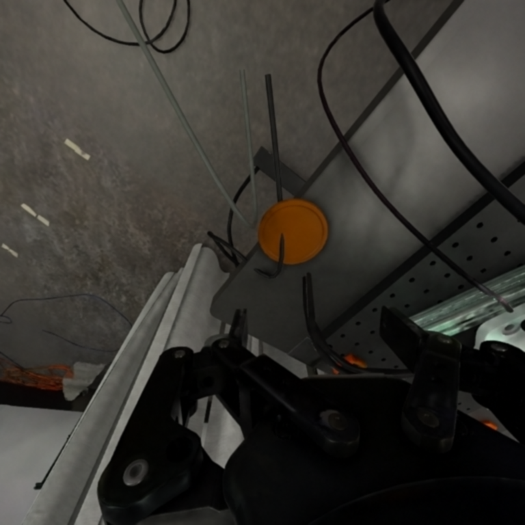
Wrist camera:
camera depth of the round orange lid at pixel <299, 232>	23.7 centimetres
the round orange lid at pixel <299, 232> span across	6.8 centimetres
